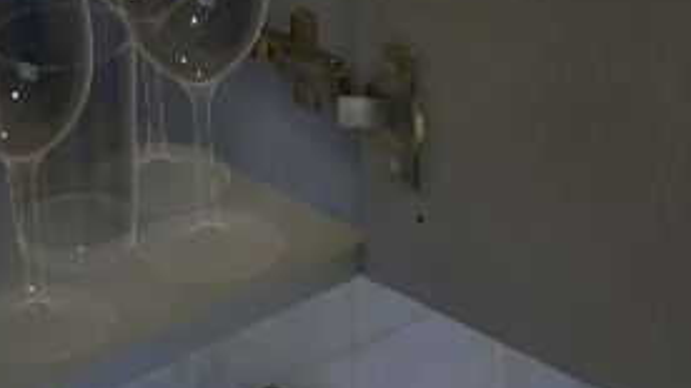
Which of the spot at pixel (166,379) and the spot at pixel (391,284) is the camera farther from?
The spot at pixel (166,379)

Of the spot at pixel (642,201) and the spot at pixel (374,329), which sits deeper in the scene?
The spot at pixel (374,329)

From the camera, how far is the spot at pixel (331,181)?
1.77 m

